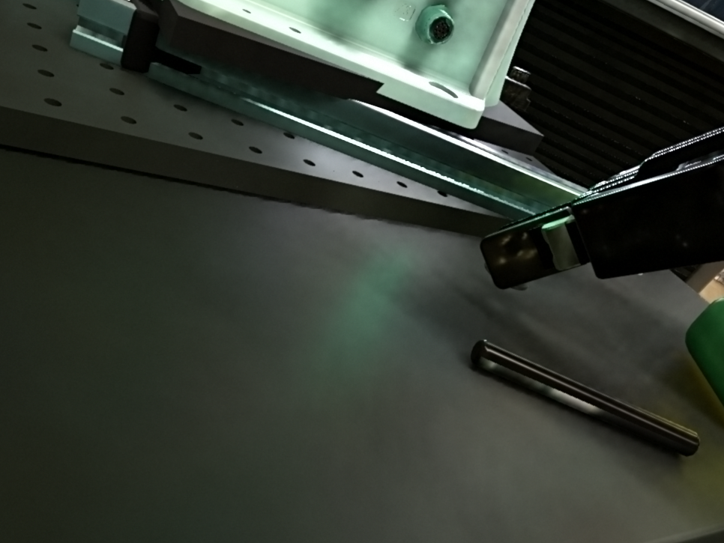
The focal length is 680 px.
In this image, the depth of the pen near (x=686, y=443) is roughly 240 mm.
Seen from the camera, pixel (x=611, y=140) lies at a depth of 805 mm.
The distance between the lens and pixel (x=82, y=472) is 135 mm.
